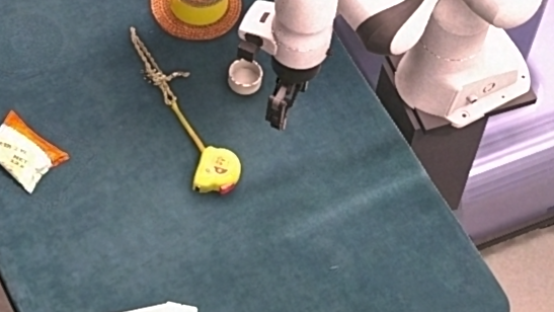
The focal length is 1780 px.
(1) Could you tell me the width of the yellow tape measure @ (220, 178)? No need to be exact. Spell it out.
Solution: seven centimetres
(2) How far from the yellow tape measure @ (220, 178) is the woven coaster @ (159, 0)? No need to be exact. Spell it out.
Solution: thirty-nine centimetres
